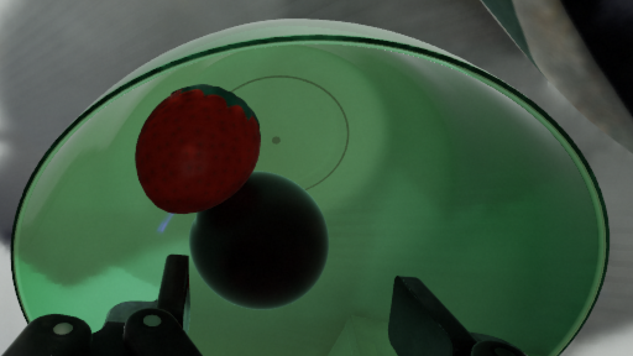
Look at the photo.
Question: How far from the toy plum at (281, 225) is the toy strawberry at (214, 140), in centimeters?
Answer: My estimate is 3.9 cm.

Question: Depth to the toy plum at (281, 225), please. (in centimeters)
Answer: Its depth is about 17.9 cm.

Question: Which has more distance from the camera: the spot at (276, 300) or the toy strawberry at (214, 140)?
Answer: The spot at (276, 300) is further away.

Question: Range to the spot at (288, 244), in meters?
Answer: It's about 0.179 m away.

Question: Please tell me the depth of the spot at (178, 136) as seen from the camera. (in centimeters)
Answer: Approximately 15.5 cm.

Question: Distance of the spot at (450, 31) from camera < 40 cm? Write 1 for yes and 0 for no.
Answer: 1

